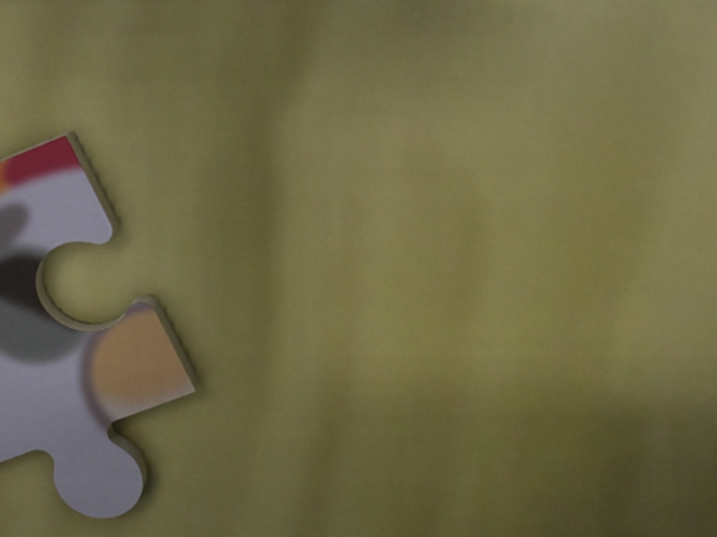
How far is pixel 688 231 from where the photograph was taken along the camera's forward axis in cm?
11.4

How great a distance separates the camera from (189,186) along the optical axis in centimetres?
11.6

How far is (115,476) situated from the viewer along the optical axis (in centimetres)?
12.5

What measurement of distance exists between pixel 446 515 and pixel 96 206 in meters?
0.051

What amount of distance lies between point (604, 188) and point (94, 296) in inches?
2.11

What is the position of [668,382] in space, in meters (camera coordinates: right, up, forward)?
(0.033, -0.012, 0.120)

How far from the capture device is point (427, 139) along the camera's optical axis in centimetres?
11.2

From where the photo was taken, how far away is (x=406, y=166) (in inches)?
4.47

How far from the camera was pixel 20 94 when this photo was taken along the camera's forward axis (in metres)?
0.114

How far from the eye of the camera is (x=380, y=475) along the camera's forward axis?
0.412 ft

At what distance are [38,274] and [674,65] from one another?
2.63 inches

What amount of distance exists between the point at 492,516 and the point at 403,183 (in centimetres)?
4.0

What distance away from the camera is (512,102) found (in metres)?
0.111

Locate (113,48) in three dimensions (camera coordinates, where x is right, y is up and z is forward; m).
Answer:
(-0.024, 0.021, 0.111)

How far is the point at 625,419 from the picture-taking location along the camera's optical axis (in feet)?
0.398

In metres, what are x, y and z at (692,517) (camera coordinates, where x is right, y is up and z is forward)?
(0.037, -0.028, 0.125)

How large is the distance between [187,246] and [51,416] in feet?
0.078
